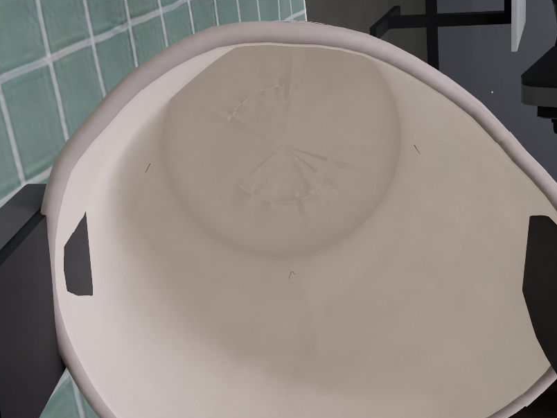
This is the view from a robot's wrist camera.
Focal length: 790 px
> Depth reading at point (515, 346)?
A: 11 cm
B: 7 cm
A
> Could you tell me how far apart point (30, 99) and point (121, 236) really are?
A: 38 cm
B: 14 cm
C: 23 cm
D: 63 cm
C
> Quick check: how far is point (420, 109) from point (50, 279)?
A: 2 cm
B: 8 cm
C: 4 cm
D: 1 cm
B
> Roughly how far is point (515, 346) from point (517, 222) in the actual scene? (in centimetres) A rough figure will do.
2 cm
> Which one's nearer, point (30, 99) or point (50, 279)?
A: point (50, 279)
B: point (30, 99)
A
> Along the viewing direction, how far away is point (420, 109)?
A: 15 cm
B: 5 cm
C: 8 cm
A
